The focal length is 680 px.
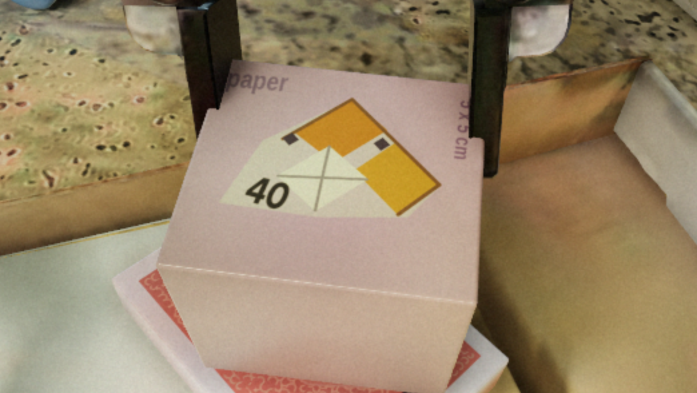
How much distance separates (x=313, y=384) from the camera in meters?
0.174

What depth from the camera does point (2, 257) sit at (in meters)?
0.214

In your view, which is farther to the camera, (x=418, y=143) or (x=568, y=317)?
(x=568, y=317)

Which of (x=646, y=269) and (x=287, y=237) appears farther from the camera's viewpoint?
(x=646, y=269)

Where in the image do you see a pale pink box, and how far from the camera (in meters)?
(310, 253), 0.131 meters

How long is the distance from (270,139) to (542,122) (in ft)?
0.521

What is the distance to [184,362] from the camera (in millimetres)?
176

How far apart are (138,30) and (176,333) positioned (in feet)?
0.259

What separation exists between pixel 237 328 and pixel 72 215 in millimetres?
101

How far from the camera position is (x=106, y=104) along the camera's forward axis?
0.295 metres

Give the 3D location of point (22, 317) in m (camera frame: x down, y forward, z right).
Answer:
(0.035, 0.201, -0.096)

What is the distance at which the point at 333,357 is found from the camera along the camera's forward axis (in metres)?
0.155

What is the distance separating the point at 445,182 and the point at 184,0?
0.065m

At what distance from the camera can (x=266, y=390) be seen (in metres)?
0.172

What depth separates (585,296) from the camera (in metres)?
0.243

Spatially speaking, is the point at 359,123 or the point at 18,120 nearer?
the point at 359,123

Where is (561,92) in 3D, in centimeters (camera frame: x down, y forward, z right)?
(-4.0, 26.6, 8.3)

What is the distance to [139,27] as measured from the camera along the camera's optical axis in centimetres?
14.8
